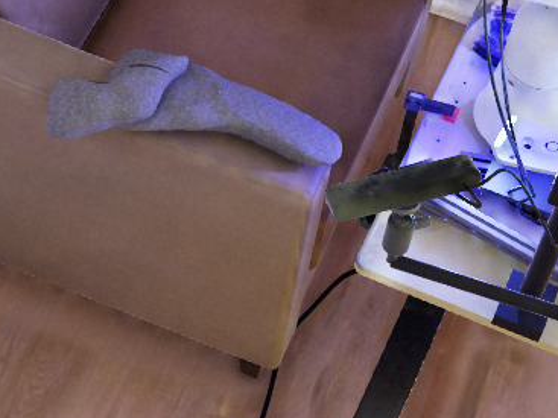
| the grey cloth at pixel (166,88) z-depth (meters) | 2.38 |
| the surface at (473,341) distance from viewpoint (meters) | 3.06 |
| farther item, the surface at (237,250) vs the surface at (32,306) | surface at (32,306) |
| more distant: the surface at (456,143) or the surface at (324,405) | surface at (324,405) |
